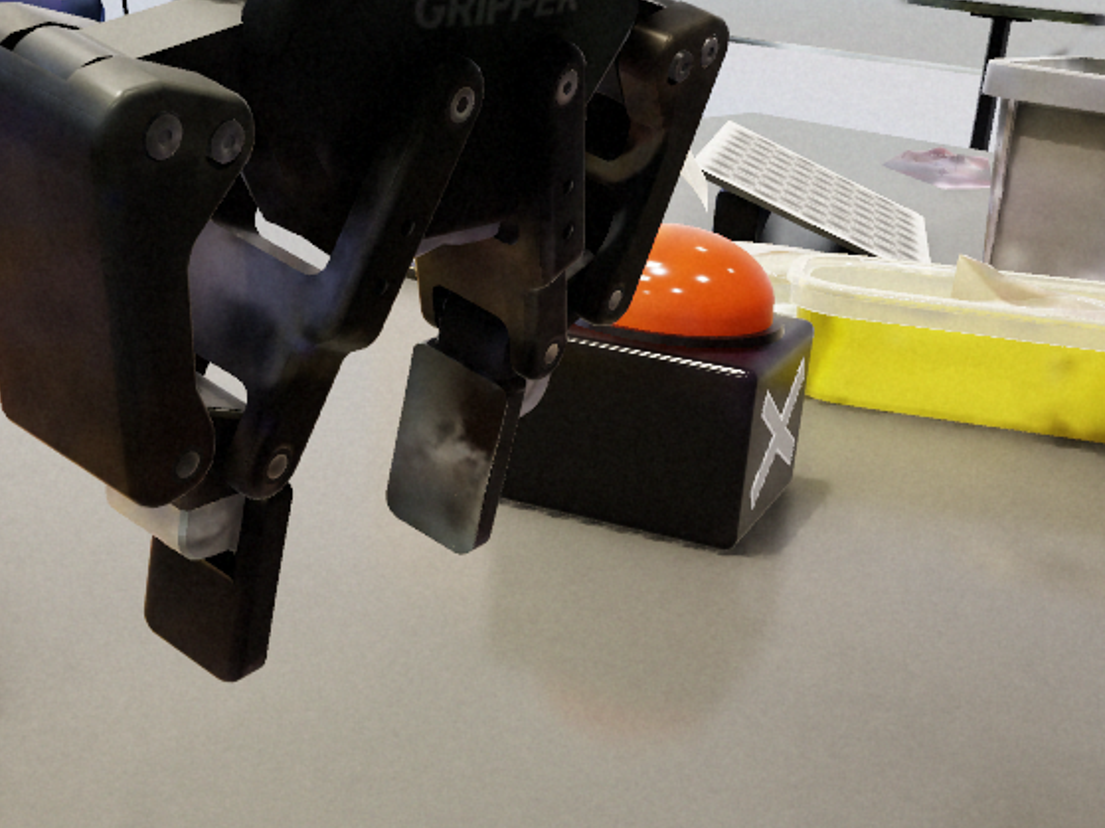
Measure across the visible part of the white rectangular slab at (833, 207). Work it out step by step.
Actual size ≈ 20.0 cm
Opposite edges: (705, 144), (928, 254)
Size in the image = sqrt((928 - 705)^2 + (254 - 144)^2) = 249 px
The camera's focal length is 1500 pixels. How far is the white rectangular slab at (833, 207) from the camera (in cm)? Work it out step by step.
Distance from the camera = focal length * actual size / size in the image = 1500 * 20.0 / 249 = 120.5 cm
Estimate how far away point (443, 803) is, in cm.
41.3
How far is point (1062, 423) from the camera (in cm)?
79.6
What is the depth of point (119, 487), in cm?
19.4
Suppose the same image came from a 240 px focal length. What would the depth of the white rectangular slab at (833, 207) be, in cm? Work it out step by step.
Distance from the camera = focal length * actual size / size in the image = 240 * 20.0 / 249 = 19.3 cm
